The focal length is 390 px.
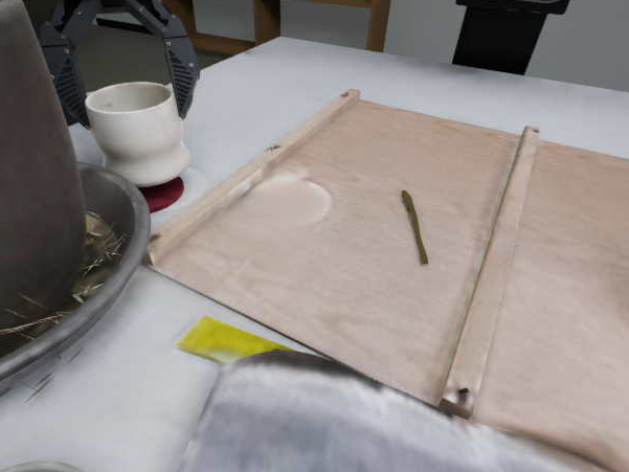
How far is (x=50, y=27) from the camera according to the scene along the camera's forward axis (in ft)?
1.132

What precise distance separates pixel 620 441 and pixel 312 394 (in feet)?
0.626

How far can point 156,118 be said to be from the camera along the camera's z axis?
0.358 meters

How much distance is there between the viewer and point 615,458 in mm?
234

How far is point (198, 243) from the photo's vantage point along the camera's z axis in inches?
14.19

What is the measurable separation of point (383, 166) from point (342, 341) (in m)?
0.265

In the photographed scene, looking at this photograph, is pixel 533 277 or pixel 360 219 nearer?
pixel 533 277

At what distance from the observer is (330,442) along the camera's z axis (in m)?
0.201

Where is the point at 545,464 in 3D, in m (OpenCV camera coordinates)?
(0.129, 0.128, 0.223)

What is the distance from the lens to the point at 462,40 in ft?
2.741

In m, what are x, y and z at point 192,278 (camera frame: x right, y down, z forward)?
(-0.105, 0.037, 0.325)

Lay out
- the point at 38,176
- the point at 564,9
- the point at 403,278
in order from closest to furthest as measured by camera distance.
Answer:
the point at 38,176 → the point at 403,278 → the point at 564,9

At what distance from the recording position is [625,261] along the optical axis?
14.57 inches

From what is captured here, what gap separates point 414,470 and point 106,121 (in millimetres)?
360

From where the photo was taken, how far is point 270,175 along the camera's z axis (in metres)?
0.459

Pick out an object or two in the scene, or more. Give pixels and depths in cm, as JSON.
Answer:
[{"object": "white cup", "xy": [144, 136], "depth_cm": 35.8}, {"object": "thin stick", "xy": [423, 254], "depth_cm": 35.9}, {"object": "grey pot saucer", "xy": [100, 185], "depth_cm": 37.4}]

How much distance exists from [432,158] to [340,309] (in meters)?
0.285

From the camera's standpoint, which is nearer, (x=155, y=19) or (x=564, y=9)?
(x=155, y=19)
